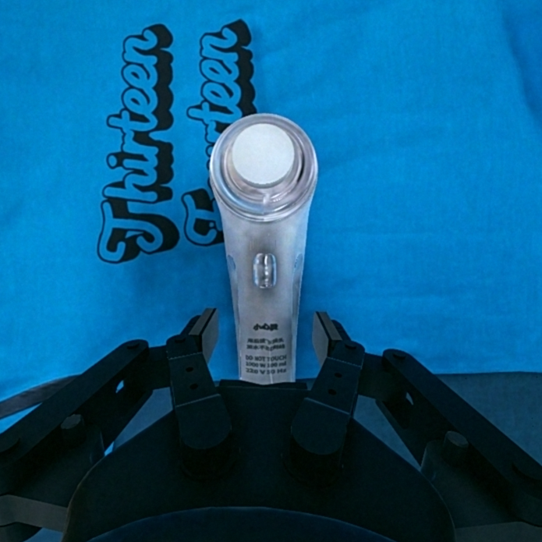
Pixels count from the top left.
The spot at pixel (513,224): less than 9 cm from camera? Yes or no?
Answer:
no
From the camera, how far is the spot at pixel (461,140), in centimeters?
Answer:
Approximately 22 cm.
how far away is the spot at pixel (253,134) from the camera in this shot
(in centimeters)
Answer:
12 cm.
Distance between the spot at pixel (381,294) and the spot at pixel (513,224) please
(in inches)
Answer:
I get 5 in.
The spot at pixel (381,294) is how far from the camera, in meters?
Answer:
Looks like 0.22 m.
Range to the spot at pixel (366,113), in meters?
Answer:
Roughly 0.22 m.
